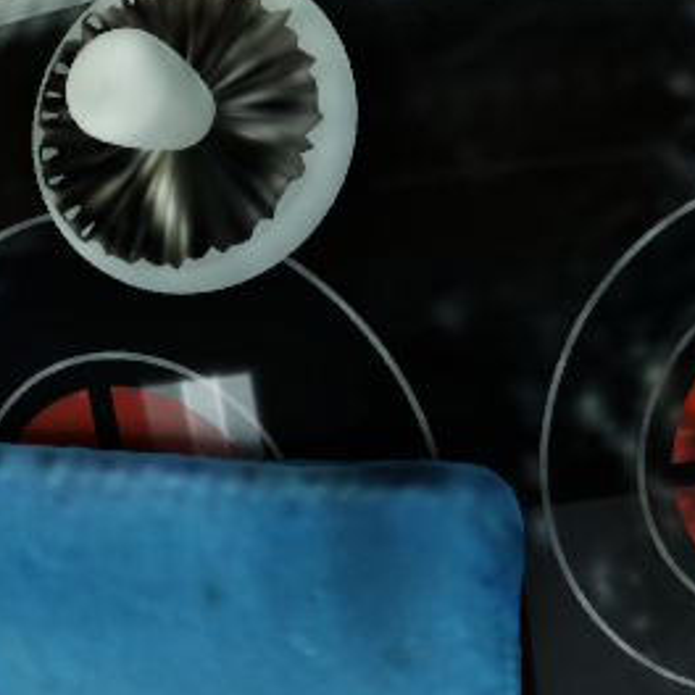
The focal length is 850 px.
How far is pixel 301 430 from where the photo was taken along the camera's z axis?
5.18 inches

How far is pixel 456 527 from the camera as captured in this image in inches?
4.86

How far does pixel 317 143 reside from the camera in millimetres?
104

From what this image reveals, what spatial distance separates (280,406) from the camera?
0.13 meters

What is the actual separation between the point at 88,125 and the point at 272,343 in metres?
0.05

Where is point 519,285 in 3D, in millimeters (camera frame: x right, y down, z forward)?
(25, -9, 123)

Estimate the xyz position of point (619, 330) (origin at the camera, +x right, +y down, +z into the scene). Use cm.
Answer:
(4.0, -0.3, 12.2)

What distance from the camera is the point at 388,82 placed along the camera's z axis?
0.399ft

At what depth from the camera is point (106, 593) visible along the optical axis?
0.441 ft

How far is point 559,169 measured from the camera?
0.12 meters

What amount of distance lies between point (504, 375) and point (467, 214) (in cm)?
2.5

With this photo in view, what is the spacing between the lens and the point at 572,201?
12.0 cm

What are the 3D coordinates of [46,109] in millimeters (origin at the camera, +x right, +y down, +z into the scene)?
(-42, -32, 111)

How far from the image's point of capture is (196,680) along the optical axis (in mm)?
134
